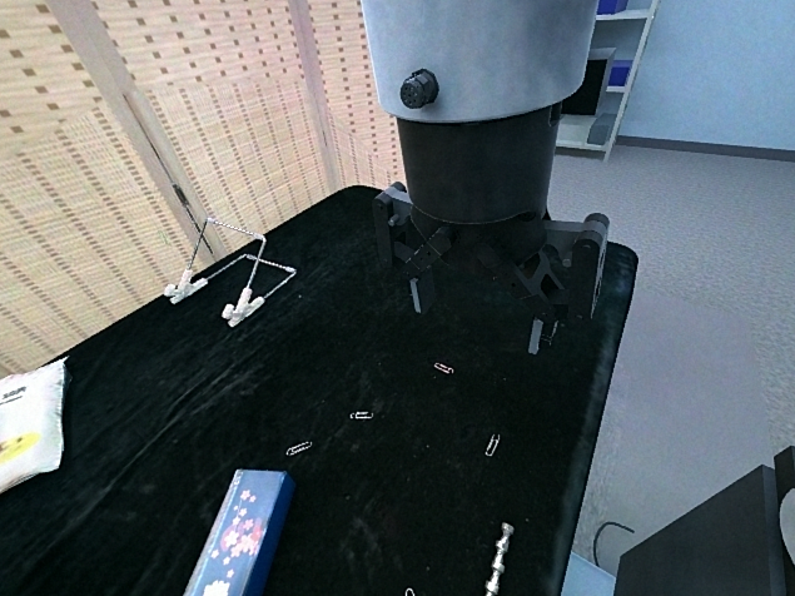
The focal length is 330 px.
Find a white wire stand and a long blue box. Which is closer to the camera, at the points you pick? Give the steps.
White wire stand: at (244, 312), depth: about 55.2 cm
Long blue box: at (244, 515), depth: about 30.6 cm
Compare the depths: 30.6 < 55.2
Answer: long blue box
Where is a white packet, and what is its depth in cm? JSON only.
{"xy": [30, 423], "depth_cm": 40.1}
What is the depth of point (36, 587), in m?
0.305
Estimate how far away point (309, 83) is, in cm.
97.0
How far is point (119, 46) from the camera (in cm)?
57.0
